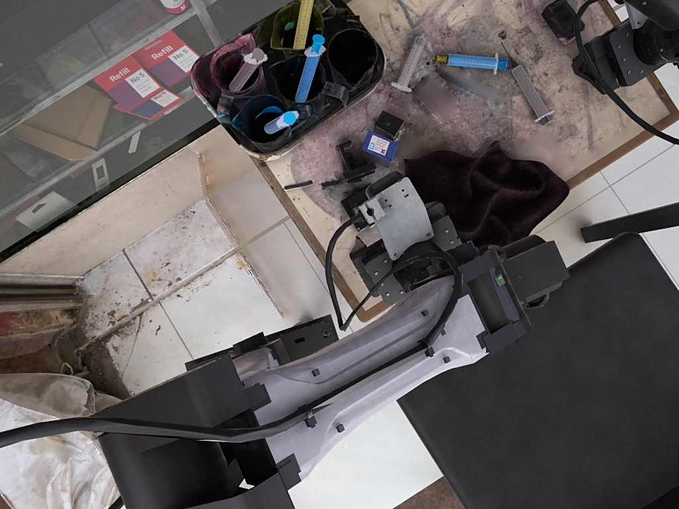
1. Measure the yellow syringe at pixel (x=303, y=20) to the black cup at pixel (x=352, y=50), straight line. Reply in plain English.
8.0 cm or so.
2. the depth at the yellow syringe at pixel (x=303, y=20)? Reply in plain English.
Estimated at 64.8 cm.
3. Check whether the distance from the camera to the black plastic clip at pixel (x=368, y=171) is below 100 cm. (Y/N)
Y
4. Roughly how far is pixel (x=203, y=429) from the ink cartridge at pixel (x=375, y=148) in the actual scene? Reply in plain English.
Estimated: 50.6 cm.
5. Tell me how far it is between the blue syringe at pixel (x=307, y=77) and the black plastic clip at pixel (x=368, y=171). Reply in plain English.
~14.5 cm
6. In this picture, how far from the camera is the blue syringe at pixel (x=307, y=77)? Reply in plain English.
The depth is 64.7 cm.
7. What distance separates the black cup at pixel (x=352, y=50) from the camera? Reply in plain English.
Around 69.1 cm.
